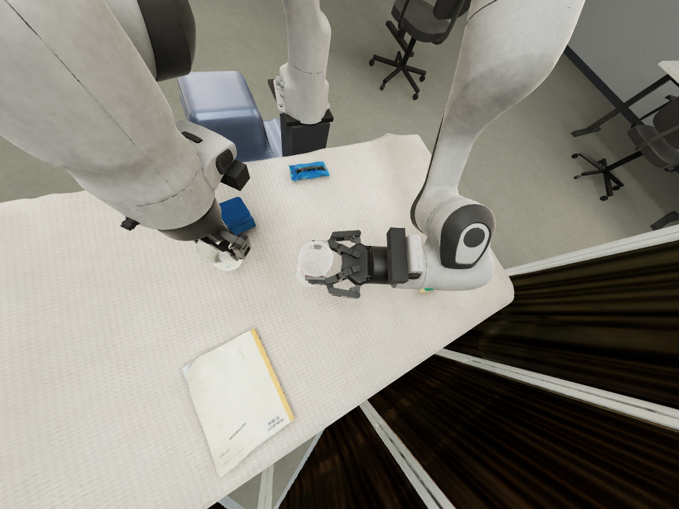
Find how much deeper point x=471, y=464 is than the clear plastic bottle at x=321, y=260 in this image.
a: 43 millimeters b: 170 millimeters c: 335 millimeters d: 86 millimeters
b: 170 millimeters
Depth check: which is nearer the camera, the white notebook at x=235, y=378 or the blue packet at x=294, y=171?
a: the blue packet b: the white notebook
b: the white notebook
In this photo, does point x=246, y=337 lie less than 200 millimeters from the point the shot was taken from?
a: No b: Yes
a: No
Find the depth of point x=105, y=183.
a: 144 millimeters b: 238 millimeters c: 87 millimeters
a: 144 millimeters
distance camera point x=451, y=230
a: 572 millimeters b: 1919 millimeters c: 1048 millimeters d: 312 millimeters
d: 312 millimeters
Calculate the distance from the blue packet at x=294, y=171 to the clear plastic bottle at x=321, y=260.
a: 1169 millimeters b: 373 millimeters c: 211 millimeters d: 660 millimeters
b: 373 millimeters
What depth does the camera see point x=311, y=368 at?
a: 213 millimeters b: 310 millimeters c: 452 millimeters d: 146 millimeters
c: 452 millimeters
